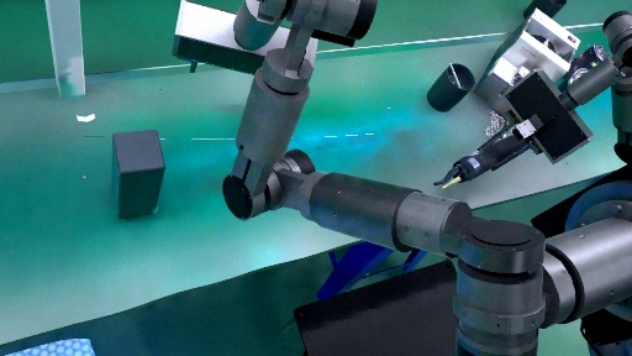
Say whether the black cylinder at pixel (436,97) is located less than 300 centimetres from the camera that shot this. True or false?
True.
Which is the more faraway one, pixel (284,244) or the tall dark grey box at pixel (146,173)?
Pixel (284,244).
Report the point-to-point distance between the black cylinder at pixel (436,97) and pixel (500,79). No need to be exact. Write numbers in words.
Fifteen centimetres.
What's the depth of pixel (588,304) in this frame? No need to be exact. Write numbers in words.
Fifty-one centimetres.
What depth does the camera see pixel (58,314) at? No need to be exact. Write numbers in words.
Seventy-nine centimetres.
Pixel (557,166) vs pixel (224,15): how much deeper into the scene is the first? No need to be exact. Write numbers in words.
Sixty-five centimetres.
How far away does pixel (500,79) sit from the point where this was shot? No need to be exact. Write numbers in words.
One hundred twenty-one centimetres.
